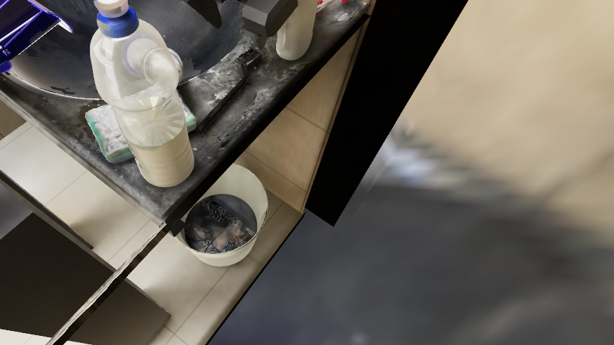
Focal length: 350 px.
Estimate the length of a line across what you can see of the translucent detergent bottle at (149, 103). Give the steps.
Physical size ≈ 6.0 cm
Edge pixels: (113, 112), (179, 97)
Apparent size = sqrt((179 - 113)^2 + (112 - 97)^2) = 68 px
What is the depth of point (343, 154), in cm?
97.9
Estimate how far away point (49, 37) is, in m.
0.69
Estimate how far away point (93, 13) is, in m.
0.75
